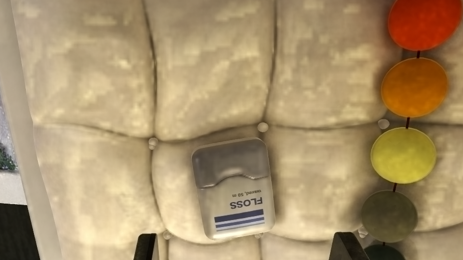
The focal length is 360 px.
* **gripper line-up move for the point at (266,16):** 15 millimeters to the right; 80 millimeters up
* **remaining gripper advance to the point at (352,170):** 53 millimeters
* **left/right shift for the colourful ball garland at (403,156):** 81 millimeters to the right
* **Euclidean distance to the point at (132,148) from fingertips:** 91 millimeters
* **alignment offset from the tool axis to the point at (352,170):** 64 millimeters to the right; 5 millimeters up
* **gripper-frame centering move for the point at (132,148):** 57 millimeters to the left; 10 millimeters up
